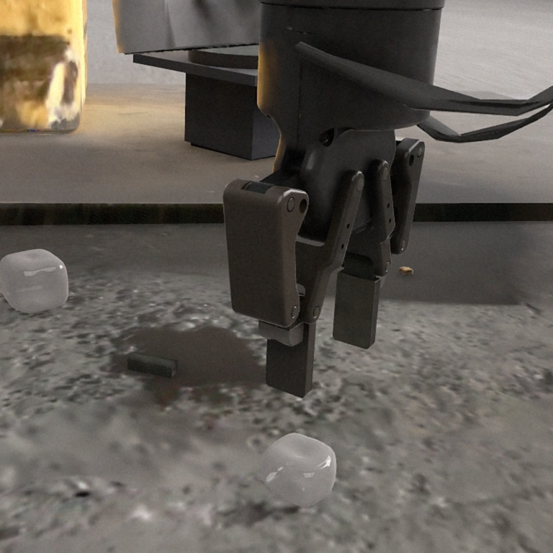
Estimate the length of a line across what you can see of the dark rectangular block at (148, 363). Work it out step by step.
True size ≈ 3.4 cm
Endpoints: (127, 359), (177, 370)
Size in the image = √((177 − 127)² + (370 − 359)²) = 51 px
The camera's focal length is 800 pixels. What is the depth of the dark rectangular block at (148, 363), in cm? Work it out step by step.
Distance from the camera = focal length × true size ÷ size in the image = 800 × 3.4 ÷ 51 = 53.3 cm
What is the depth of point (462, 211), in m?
0.876
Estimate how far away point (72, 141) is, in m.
1.102
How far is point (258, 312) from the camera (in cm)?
32.9
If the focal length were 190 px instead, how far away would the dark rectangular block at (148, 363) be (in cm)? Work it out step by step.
Distance from the camera = focal length × true size ÷ size in the image = 190 × 3.4 ÷ 51 = 12.7 cm
